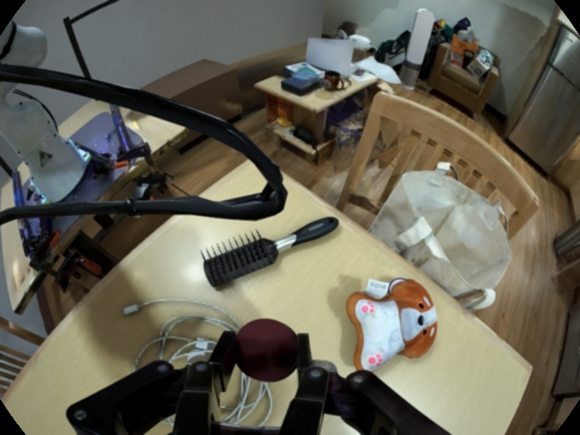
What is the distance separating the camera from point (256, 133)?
1.717 m

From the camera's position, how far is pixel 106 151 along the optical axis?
492mm

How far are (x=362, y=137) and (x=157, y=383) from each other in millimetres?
612

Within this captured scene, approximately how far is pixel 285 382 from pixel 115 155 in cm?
62.5

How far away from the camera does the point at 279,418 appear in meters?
0.230

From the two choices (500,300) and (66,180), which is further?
(500,300)

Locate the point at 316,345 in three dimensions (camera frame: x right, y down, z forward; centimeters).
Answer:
(3.5, 17.4, 28.6)

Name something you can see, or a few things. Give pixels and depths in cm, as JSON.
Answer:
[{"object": "dark red mug", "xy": [332, 78], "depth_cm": 118.3}, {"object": "white bag", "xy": [445, 214], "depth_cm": 50.0}, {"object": "black hair brush", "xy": [211, 269], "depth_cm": 33.6}, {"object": "white charging cable", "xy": [133, 307], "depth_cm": 29.6}]

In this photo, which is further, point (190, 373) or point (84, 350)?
point (84, 350)

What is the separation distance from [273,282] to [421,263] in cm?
26.0

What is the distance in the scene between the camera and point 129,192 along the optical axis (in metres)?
1.410

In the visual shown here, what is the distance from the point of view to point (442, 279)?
33.3 cm

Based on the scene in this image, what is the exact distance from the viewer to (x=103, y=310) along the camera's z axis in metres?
0.292

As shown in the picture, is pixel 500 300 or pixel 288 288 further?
pixel 500 300

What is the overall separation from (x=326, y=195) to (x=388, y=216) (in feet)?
3.150

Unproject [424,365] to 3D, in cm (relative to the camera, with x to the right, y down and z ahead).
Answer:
(19.8, 21.8, 25.9)

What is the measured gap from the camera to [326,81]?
3.980 feet

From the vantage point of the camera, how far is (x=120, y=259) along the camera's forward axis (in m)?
1.138
